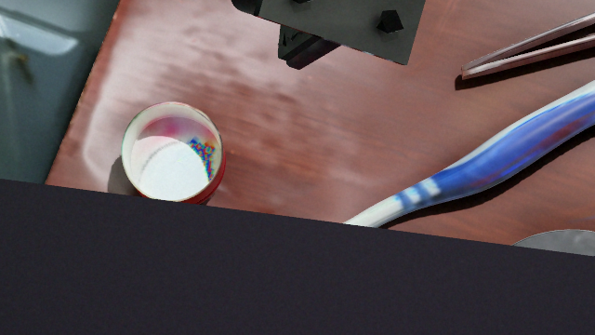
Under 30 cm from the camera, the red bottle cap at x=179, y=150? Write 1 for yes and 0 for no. 0
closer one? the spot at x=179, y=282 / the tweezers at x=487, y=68 spot at x=179, y=282
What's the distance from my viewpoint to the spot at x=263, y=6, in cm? 33.4
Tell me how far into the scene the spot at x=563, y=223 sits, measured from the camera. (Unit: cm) 65.6
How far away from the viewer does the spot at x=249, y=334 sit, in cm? 24.7
